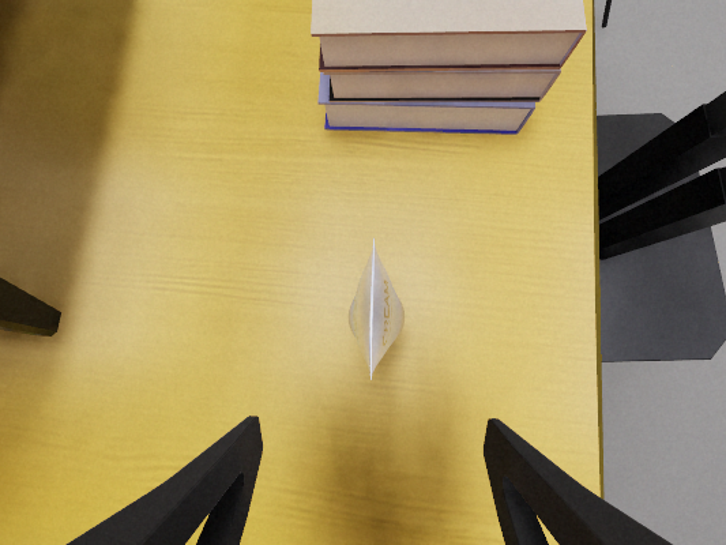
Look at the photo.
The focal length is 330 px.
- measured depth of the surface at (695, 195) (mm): 452
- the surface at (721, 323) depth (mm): 718
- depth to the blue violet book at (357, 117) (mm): 271
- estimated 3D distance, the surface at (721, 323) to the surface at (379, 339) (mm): 991
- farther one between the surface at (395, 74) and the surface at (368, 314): surface at (395, 74)
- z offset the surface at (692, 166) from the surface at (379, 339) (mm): 375
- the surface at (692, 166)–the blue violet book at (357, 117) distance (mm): 582
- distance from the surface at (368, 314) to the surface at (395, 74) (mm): 177
